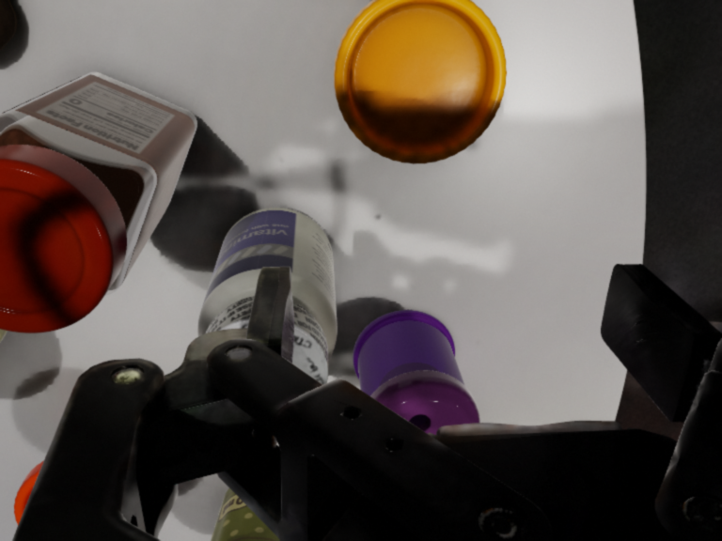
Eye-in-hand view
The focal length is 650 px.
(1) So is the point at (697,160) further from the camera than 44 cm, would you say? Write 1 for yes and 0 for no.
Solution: 1
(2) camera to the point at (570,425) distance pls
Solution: 10.5 cm
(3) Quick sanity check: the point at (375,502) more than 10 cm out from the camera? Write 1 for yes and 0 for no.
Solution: 0
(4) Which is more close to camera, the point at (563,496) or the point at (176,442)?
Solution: the point at (563,496)
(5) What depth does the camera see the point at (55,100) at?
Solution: 18.8 cm
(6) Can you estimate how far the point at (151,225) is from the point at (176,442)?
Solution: 11.5 cm
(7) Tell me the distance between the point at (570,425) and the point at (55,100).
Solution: 16.5 cm
